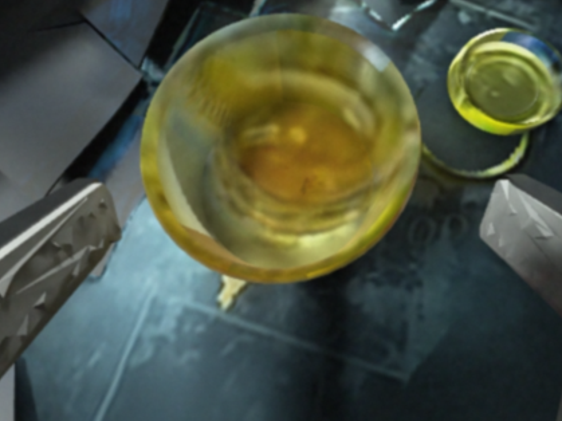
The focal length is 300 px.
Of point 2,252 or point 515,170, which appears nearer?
point 2,252

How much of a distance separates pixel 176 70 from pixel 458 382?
0.17 m

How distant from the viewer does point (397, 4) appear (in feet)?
0.57

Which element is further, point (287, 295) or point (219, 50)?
point (287, 295)

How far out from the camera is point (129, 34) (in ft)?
0.49

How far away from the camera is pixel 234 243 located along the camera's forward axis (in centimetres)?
9.3

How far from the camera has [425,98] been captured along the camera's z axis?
16.1 cm

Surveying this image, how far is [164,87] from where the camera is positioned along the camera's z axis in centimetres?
6.7

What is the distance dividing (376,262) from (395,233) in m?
0.02

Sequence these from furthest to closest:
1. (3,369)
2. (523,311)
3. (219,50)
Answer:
(523,311)
(219,50)
(3,369)

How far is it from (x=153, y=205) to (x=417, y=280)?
129 millimetres

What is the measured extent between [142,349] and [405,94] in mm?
152

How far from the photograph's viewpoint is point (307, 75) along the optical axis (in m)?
0.09

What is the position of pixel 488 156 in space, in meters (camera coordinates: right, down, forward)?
(0.110, -0.029, 0.154)

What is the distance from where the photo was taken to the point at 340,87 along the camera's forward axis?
0.279 ft

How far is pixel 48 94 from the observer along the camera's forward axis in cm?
14.4

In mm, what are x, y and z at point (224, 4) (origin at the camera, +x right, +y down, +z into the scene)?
(-34, -125, 179)
